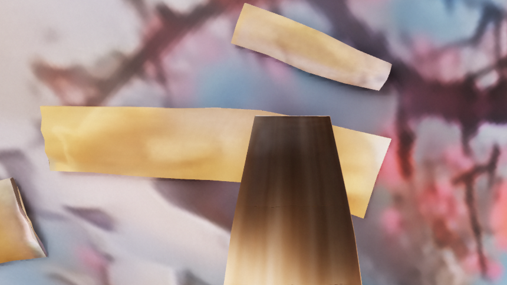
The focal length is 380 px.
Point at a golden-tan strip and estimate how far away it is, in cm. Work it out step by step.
Position in the image: (145, 135)
Edges: (160, 177), (164, 108)
Size in pixels = √((164 − 160)² + (177 − 108)²) = 69 px
Real size ≈ 2.2 cm
Distance from the camera = focal length × real size ÷ size in pixels = 380 × 2.2 ÷ 69 = 12.1 cm
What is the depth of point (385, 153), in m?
0.118
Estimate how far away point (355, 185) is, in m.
0.122
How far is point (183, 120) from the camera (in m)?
0.114
